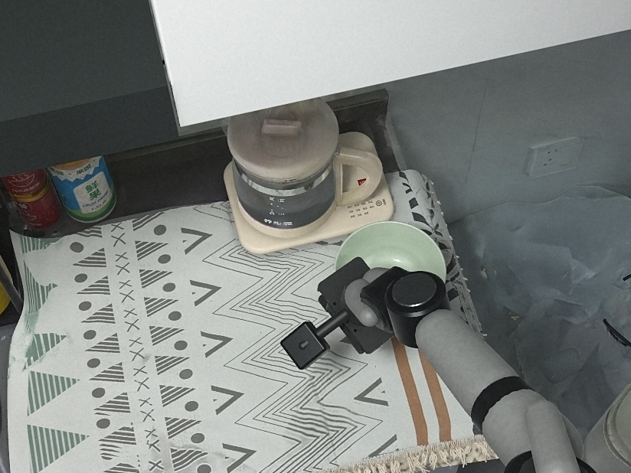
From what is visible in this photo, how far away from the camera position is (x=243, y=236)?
162.3 centimetres

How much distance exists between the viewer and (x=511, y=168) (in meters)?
2.02

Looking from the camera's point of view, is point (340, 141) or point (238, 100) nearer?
point (238, 100)

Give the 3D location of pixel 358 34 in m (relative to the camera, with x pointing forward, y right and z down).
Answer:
(0.835, 0.031, -0.144)

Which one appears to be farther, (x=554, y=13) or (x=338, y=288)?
(x=338, y=288)

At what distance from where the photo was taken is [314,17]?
2.643 feet

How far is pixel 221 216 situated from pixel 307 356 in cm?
38.3

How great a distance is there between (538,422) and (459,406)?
0.51 m

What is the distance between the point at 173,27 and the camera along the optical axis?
77.7cm

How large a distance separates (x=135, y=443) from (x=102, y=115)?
2.501ft

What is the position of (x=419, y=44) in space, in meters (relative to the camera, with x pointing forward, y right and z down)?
(0.864, 0.077, -0.142)

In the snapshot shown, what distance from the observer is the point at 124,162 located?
1669mm

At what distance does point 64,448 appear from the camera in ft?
4.93

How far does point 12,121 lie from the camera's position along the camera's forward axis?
0.81 m

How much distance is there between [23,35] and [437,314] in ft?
1.71

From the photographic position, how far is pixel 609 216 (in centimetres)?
212.2

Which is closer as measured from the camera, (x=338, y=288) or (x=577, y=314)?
(x=338, y=288)
